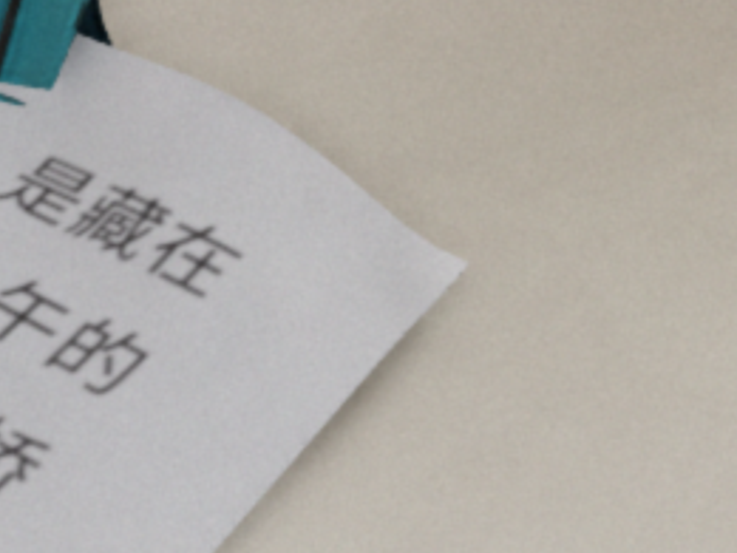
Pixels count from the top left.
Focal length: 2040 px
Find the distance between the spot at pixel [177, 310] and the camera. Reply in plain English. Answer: In camera coordinates, the spot at pixel [177, 310] has a depth of 34.7 centimetres.
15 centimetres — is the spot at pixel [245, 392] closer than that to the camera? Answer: No
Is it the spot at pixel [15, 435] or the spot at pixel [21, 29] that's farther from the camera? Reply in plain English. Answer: Of the spot at pixel [15, 435] and the spot at pixel [21, 29], the one sitting further away is the spot at pixel [21, 29].
